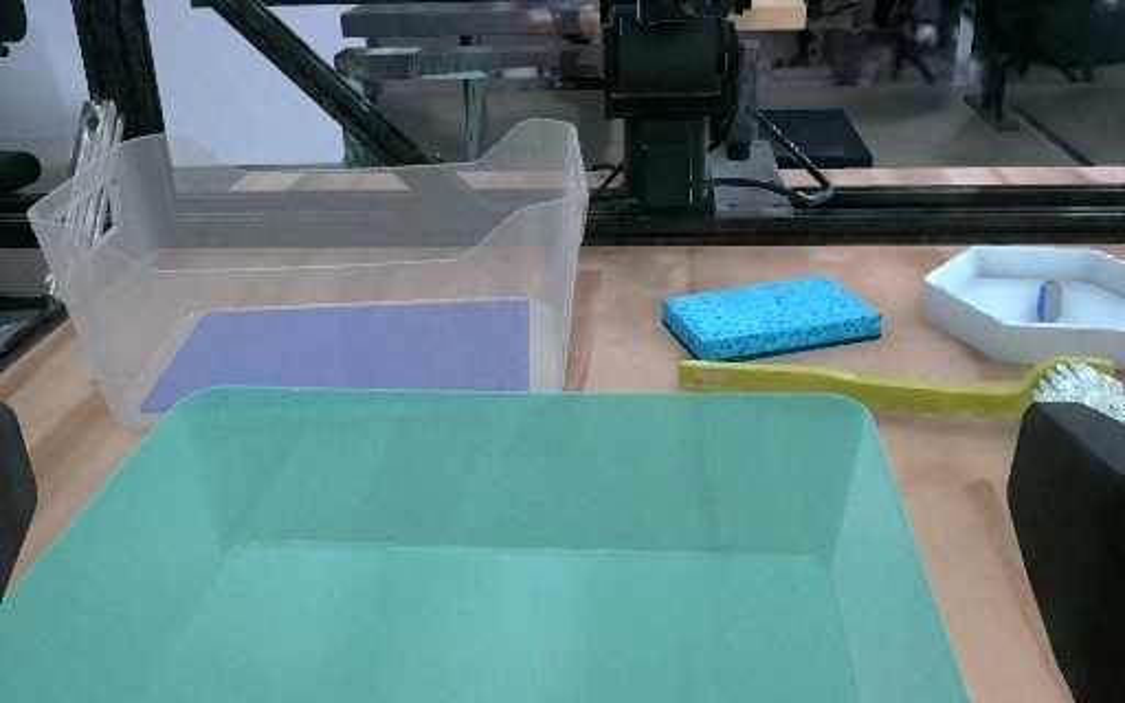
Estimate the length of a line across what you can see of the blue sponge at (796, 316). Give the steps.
Real size ~ 10.8 cm
Edges: (672, 334), (869, 306)
Size in pixels = sqrt((869 - 672)**2 + (334 - 306)**2) = 199 px
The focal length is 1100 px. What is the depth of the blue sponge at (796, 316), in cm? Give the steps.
Distance from the camera = focal length * real size / size in pixels = 1100 * 10.8 / 199 = 59.7 cm
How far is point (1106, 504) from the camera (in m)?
0.076
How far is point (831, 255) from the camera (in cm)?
71.2
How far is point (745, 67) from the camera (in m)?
1.681
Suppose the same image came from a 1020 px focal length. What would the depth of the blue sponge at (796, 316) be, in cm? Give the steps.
Distance from the camera = focal length * real size / size in pixels = 1020 * 10.8 / 199 = 55.4 cm
